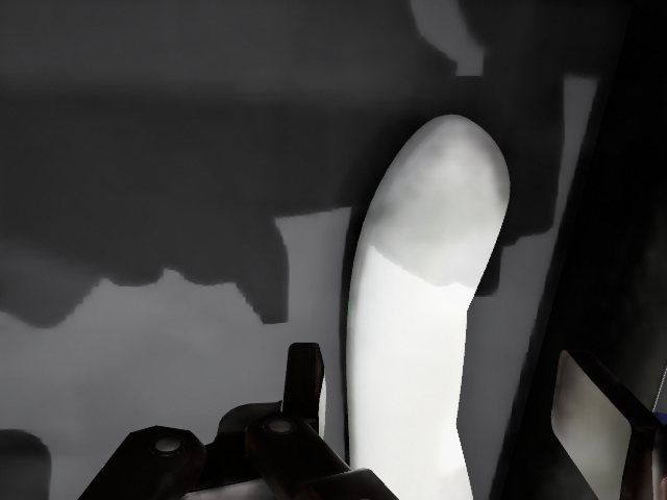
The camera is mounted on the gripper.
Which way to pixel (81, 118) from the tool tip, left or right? Left
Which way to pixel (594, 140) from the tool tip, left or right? Right
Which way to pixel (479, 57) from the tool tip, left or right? Right
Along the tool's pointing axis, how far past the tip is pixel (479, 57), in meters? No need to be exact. 0.04 m
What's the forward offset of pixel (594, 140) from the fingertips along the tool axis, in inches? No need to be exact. 2 in
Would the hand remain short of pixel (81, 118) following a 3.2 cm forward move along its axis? No
